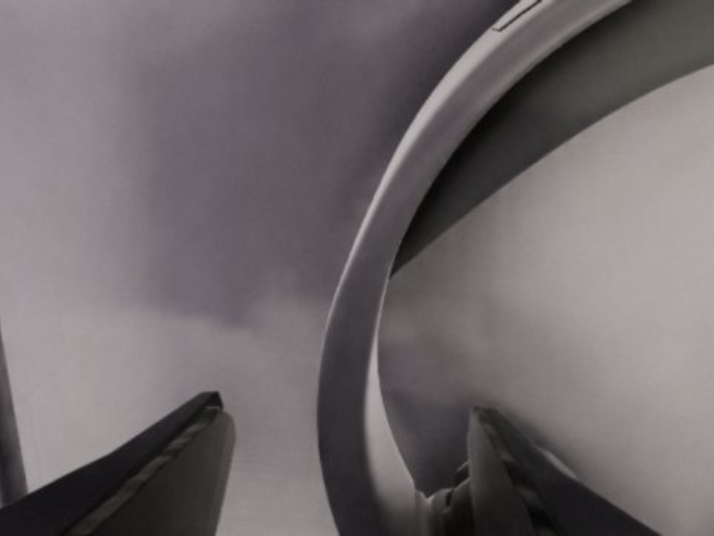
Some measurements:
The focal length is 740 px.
Prompt: Does the point at (659, 451) sit beyond the 3 inches mark from the camera? True or false?
Response: True

Prompt: Report the depth value at the point at (214, 283).
Response: 6.5 inches

Prompt: Is the point at (292, 436) or is the point at (345, 445) the farther one from the camera?
Response: The point at (292, 436)

Prompt: Need depth of the point at (418, 274) from the camera.
Response: 6.4 inches

Prompt: What's the camera-distance offset of the point at (448, 505) beyond the point at (500, 46)?
Response: 2.6 inches

